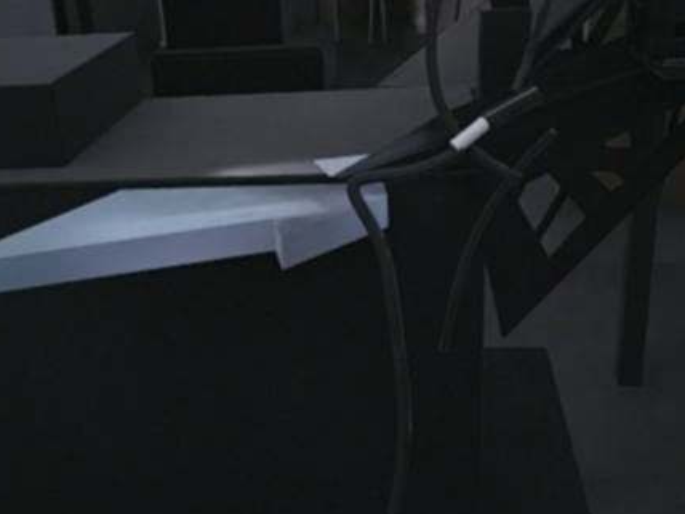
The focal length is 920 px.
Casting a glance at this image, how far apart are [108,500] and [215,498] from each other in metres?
0.101

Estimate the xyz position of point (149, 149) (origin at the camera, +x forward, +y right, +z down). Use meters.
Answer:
(0.781, -0.164, -0.091)

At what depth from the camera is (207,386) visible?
2.560ft

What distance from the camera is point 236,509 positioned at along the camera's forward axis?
83.0 centimetres

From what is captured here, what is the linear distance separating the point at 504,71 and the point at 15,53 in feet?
1.465

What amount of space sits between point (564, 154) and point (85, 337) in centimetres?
41.3

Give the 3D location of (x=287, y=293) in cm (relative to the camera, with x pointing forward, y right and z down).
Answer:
(74.0, -4.4, 3.0)

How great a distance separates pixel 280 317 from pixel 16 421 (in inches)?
10.52

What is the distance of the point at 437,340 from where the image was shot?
0.747 m

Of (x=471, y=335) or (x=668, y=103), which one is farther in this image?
(x=471, y=335)

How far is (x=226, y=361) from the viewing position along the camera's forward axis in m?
0.769

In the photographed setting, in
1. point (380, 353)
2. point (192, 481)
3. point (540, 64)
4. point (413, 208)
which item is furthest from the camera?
point (540, 64)

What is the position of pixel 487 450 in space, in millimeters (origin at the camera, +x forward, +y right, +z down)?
(1021, 159, 213)

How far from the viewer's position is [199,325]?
757 millimetres

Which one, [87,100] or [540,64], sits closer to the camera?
[87,100]

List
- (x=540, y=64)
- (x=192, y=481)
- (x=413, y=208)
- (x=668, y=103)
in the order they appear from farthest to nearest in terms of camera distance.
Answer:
(x=540, y=64) → (x=192, y=481) → (x=413, y=208) → (x=668, y=103)

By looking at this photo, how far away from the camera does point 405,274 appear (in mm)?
726

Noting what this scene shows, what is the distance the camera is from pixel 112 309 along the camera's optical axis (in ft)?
2.485

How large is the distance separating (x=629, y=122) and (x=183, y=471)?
0.478m

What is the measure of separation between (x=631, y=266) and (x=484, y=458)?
657 millimetres

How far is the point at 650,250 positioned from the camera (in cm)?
153.0

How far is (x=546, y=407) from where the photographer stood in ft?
3.593

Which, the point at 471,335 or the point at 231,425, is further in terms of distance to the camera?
the point at 231,425
